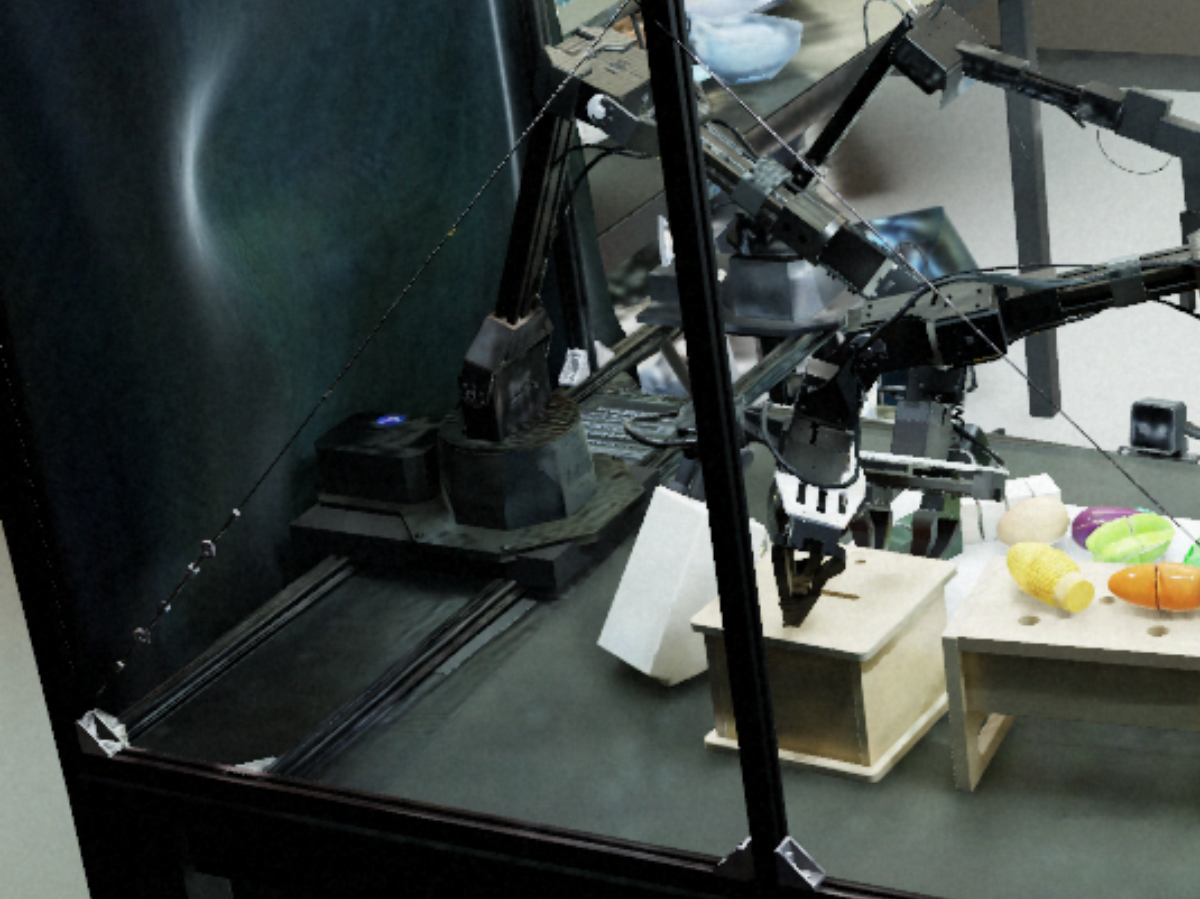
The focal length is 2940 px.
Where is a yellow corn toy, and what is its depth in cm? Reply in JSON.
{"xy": [1068, 590], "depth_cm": 208.1}
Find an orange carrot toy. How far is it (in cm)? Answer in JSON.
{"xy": [1174, 595], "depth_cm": 206.7}
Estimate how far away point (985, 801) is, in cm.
212.8
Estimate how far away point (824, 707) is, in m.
2.16
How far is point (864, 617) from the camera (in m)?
2.16
